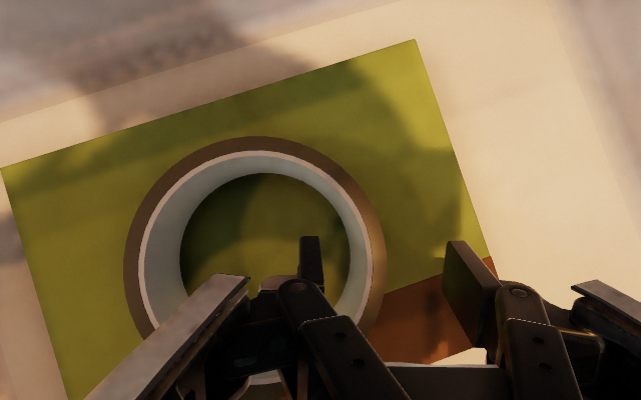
Gripper-to-surface at (60, 38) alignment offset, please.
Answer: It needs 5 inches left and 3 inches up.
Give the horizontal offset in the image from the fingertips to the surface at (211, 103).
Answer: Approximately 3 inches left.
Quick one: in the hand's frame, is the surface at (211, 103) up or down from the tool line, and how far?
Answer: 2 inches up in the tool frame.
